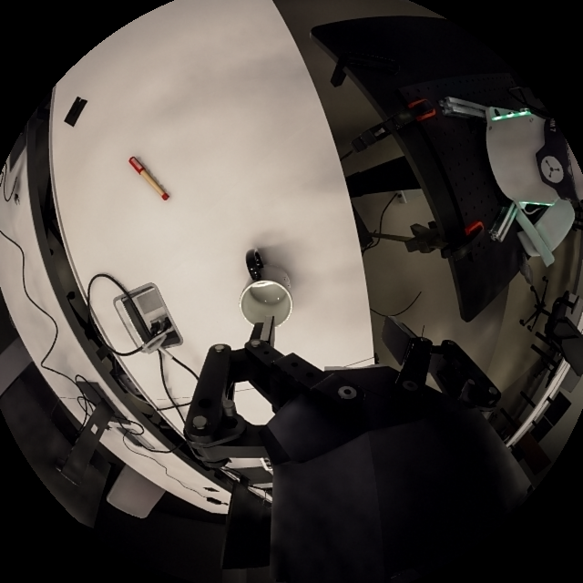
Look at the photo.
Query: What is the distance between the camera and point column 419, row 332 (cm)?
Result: 139
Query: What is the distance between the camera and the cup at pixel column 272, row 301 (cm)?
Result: 42
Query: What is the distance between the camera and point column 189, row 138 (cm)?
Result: 30
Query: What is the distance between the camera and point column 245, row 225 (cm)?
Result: 37
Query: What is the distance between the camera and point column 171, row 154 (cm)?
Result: 31
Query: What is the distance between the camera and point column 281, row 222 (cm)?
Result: 37
